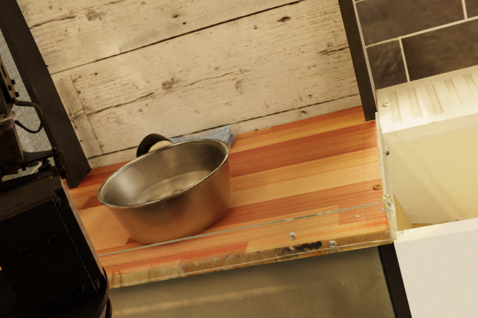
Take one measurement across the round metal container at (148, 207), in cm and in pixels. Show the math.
Real size: about 10.2 cm
Opposite edges: (113, 216), (230, 169)
Size in the image = sqrt((230 - 113)^2 + (216 - 169)^2) = 126 px
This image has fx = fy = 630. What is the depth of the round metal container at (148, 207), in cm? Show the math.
Depth = focal length * real size / size in the image = 630 * 10.2 / 126 = 51.0 cm
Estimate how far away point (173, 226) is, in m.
0.493
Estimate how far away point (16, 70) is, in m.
0.818
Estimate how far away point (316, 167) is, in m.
0.542
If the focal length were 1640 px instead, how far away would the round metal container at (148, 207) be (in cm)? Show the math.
Depth = focal length * real size / size in the image = 1640 * 10.2 / 126 = 132.8 cm
